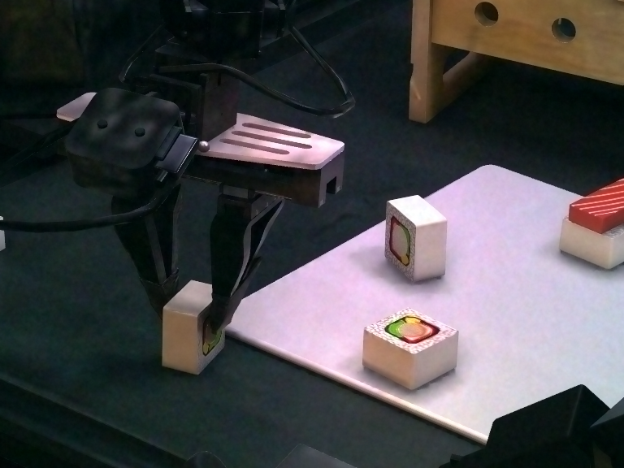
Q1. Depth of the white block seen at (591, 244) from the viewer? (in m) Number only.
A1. 1.42

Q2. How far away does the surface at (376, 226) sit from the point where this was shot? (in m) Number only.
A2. 1.46

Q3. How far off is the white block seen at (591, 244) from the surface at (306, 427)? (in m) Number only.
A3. 0.25

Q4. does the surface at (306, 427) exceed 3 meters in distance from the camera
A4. No

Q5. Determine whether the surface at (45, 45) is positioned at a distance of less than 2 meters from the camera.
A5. Yes

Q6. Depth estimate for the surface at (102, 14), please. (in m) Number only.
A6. 1.56

